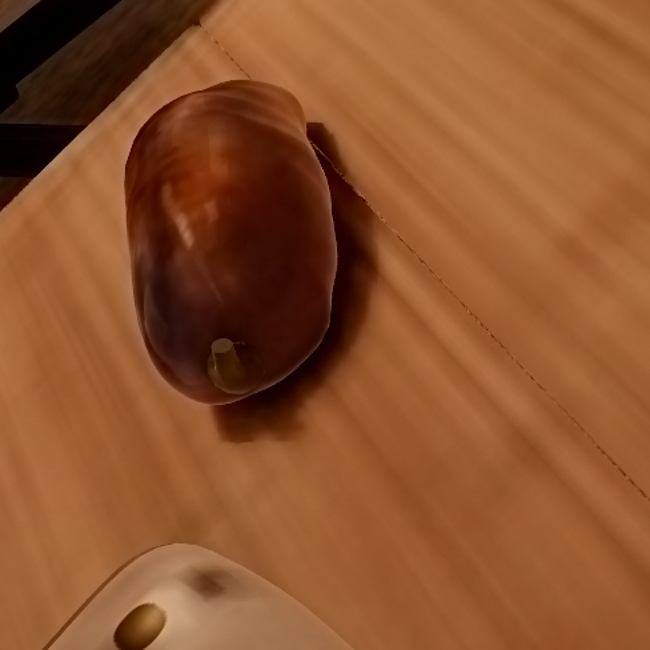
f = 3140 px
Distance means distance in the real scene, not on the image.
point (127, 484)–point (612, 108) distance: 5.5 in.
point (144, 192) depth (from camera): 27.0 in.
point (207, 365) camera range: 26.0 in.
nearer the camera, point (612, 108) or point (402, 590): Point (402, 590).
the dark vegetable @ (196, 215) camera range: 26.2 in.
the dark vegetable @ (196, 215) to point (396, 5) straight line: 6.0 in.
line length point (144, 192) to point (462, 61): 3.7 in.
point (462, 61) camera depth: 29.0 in.
